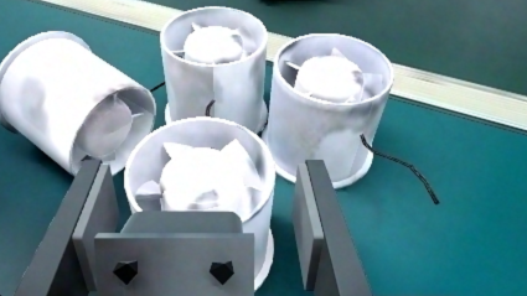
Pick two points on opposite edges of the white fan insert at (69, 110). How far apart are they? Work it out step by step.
True span ≈ 4.9 cm
Edges: (47, 153), (97, 57)
Span in the image = sqrt((97 - 47)^2 + (153 - 57)^2) = 108 px
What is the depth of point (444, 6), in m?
0.324
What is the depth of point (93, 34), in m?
0.294
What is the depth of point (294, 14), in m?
0.317
